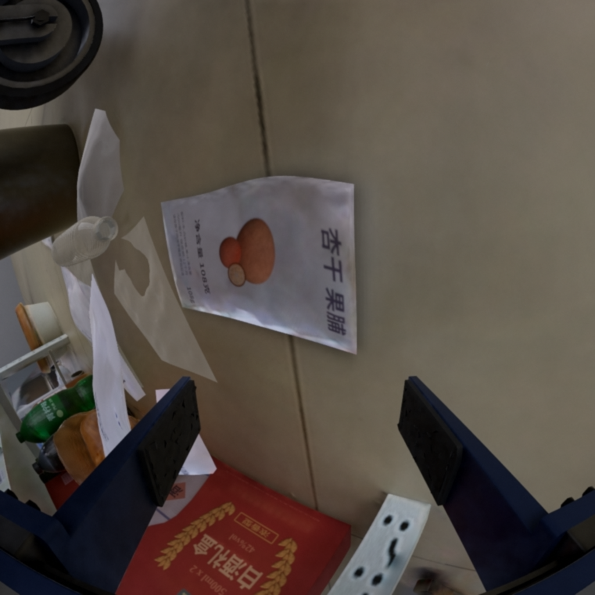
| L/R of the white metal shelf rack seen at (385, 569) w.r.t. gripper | right |
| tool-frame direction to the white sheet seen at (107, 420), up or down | down |
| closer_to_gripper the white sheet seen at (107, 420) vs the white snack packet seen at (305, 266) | white snack packet |
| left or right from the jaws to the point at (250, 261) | left |
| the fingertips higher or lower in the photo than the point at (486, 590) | higher |
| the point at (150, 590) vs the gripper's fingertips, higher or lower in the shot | lower |
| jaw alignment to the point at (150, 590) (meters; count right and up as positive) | (-0.18, -0.33) |
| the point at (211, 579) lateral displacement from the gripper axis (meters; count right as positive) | -0.11 |
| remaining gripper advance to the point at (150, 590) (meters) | 0.05 |
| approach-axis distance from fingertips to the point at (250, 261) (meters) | 0.11 |
